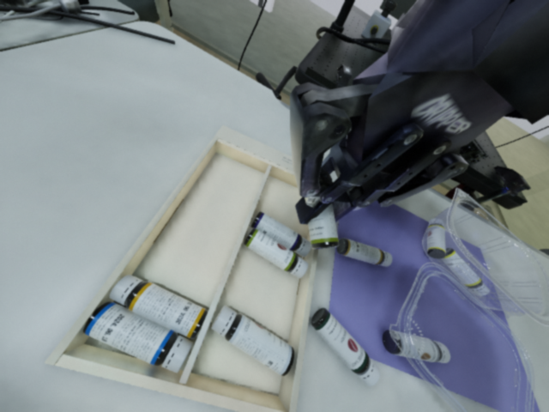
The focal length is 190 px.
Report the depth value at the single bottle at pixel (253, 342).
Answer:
0.163 m
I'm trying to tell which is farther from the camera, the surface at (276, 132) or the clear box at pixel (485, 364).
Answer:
the surface at (276, 132)
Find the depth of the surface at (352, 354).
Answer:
0.186 m
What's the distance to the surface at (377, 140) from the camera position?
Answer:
0.096 m
